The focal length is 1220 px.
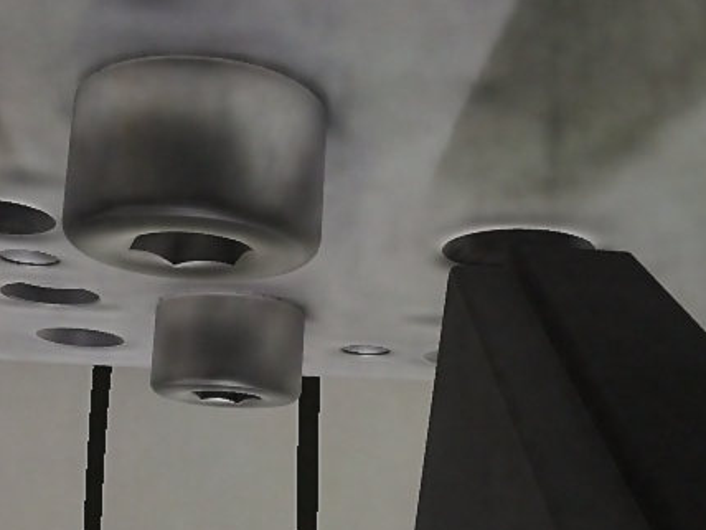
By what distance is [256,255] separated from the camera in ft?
0.206

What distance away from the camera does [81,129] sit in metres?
0.060

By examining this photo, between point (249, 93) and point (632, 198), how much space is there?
0.029 m

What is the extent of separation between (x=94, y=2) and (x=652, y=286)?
0.029 metres

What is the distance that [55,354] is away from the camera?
0.133m

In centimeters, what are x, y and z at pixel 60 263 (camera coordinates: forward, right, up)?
(9.6, -2.3, 0.0)

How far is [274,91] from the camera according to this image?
0.059 meters

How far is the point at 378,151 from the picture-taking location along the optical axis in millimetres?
70

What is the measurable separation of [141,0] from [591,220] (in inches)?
1.50

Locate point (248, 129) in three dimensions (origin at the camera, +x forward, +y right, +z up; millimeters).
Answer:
(58, -5, 6)

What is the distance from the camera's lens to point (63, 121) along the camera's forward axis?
0.221ft

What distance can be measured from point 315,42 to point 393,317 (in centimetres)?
5.5

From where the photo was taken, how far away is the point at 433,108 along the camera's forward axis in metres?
0.064

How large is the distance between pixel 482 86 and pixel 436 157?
1.0 cm

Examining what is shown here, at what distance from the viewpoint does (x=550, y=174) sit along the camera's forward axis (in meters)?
0.073

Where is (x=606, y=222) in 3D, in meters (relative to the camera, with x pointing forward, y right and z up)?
(0.081, 0.017, 0.003)

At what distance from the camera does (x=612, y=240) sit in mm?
85
